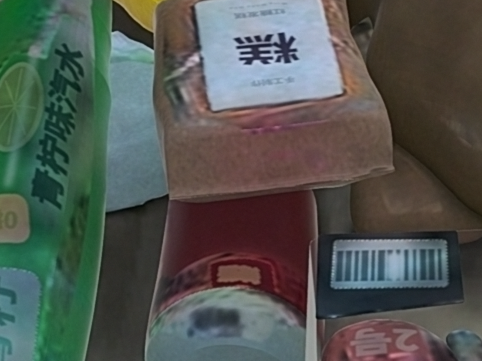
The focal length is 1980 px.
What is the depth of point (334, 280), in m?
0.631
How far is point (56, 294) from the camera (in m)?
0.653
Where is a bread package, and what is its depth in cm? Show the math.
Location: (284, 51)
Endpoints: (152, 102), (369, 76)
Apparent size = sqrt((369 - 152)^2 + (102 - 76)^2) = 219 px
True size ≈ 7.6 cm
Distance = focal length * true size / apparent size = 1980 * 7.6 / 219 = 68.7 cm
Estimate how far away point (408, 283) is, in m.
0.627
